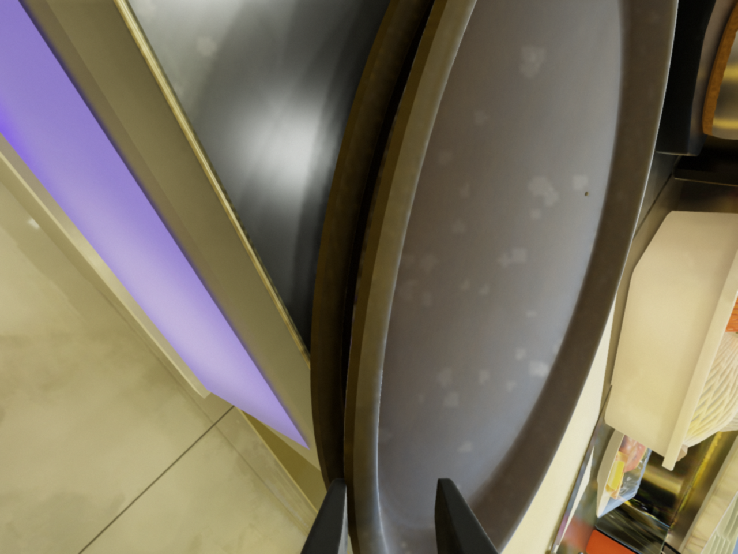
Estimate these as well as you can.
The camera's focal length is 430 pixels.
The distance of the white fruit box at (x=664, y=345) from the point at (x=695, y=356) is about 1.4 inches.
The camera is separated from the fruit plate at (x=631, y=465) by 31.6 inches.
A string stretched from the point at (x=366, y=91) to the point at (x=555, y=420) would measure 12.0 inches.
Measured from the camera, the point at (x=334, y=268) is 4.2 inches away.
For the white fruit box at (x=664, y=345) versus the point at (x=555, y=420), closer to the camera is the point at (x=555, y=420).
From the camera's viewpoint, the farther of the point at (x=366, y=91) and the point at (x=655, y=337) is the point at (x=655, y=337).
